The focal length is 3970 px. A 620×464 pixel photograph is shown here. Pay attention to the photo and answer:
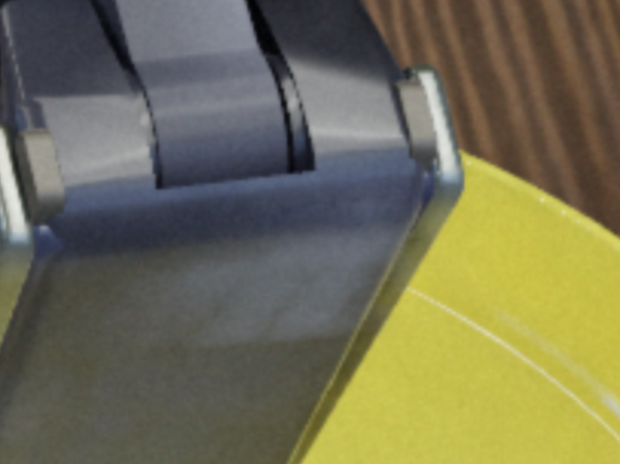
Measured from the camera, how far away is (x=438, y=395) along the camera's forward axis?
47.1 centimetres

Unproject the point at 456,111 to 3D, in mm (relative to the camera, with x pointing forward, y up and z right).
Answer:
(519, 16, 19)

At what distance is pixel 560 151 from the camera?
0.515m

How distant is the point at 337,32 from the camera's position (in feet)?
0.902

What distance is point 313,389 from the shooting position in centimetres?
29.7

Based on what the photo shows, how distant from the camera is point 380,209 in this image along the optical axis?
271 mm

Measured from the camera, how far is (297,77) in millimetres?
271

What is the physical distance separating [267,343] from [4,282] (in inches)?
1.06

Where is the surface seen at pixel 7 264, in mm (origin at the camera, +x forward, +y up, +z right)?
(264, -2, -20)

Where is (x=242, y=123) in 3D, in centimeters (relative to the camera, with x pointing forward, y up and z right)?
(26.8, 0.7, -0.5)

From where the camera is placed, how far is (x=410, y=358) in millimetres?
475

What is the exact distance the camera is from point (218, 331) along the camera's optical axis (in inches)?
11.12

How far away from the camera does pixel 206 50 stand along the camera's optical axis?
0.891 ft
